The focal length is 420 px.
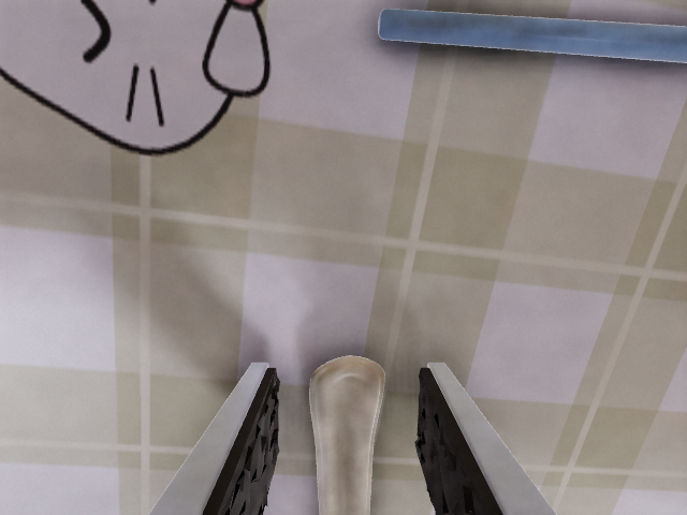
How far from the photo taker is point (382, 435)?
11.9 centimetres

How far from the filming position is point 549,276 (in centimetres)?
10.8

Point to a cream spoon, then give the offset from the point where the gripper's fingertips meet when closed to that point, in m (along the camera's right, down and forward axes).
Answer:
(350, 386), offset (0.001, -0.006, -0.002)

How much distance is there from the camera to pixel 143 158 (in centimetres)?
8.9

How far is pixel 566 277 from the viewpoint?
108 mm

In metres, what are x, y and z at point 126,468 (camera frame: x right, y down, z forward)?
(-0.059, 0.058, 0.114)

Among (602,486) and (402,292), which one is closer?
(402,292)

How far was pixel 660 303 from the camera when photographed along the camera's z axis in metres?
0.11

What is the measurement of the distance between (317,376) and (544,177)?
7.0 centimetres

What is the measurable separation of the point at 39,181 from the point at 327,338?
73mm

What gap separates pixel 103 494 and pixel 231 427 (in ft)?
0.25

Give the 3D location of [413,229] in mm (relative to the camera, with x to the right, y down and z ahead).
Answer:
(17, -7, 100)

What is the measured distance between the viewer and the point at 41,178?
0.09m

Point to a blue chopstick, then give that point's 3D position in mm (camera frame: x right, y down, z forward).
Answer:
[497, 27], at (30, -45, 82)

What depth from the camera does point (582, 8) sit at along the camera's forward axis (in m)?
0.09

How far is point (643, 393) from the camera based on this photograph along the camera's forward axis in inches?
4.83

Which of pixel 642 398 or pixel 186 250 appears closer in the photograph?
pixel 186 250

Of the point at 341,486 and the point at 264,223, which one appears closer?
the point at 264,223

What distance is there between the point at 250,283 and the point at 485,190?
0.197 feet
